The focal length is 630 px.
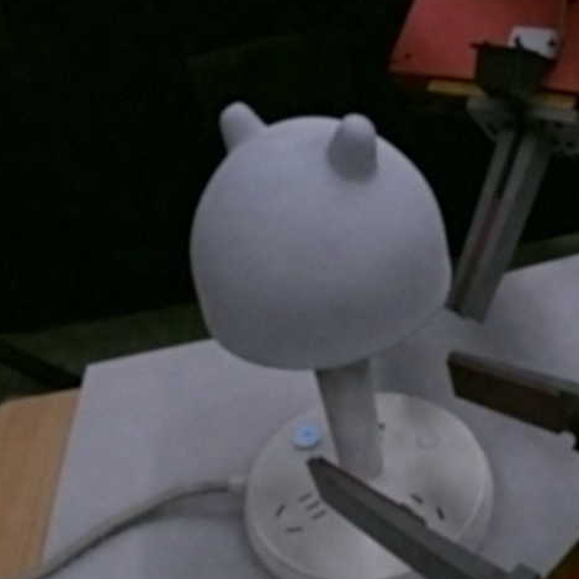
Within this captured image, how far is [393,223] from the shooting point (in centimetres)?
17.7

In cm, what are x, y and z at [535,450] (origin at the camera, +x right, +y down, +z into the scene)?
(12.9, 8.6, 30.8)

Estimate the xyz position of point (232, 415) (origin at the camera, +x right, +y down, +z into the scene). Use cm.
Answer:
(-3.5, 7.8, 38.2)

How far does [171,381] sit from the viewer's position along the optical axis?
1.380 ft

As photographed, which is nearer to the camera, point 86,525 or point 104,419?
point 86,525

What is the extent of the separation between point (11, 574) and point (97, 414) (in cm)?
12.3

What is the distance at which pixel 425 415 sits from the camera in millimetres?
309

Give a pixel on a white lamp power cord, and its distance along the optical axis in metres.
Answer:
(127, 515), 0.317 metres

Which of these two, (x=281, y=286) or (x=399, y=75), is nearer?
(x=281, y=286)

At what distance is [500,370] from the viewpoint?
22.6cm

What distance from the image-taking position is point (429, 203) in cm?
19.2

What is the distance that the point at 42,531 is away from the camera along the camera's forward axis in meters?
0.355

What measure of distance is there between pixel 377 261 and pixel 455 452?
0.488 ft

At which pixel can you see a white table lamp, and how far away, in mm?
[371, 255], 174 mm

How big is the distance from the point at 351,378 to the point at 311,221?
83mm

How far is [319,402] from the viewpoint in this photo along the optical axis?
376 millimetres

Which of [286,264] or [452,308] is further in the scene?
[452,308]

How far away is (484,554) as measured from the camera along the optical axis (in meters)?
0.266

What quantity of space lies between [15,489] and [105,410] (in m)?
0.086
